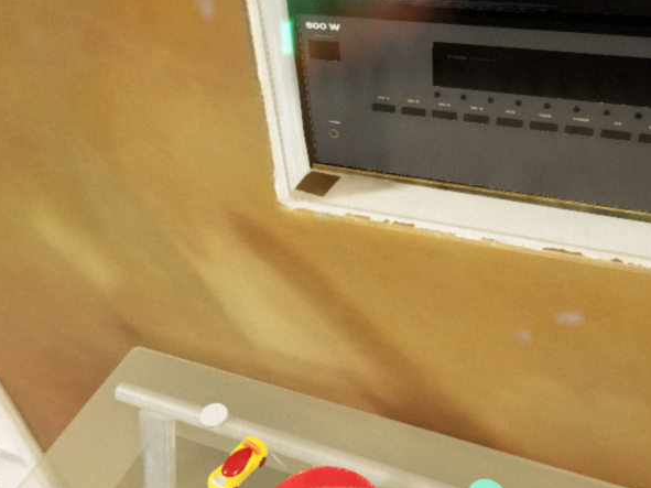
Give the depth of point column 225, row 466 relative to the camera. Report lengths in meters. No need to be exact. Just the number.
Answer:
0.72
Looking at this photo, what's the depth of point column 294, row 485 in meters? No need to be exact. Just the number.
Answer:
0.68
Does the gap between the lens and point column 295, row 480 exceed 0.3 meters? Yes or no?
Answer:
Yes.
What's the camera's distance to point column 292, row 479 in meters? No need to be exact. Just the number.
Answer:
0.67
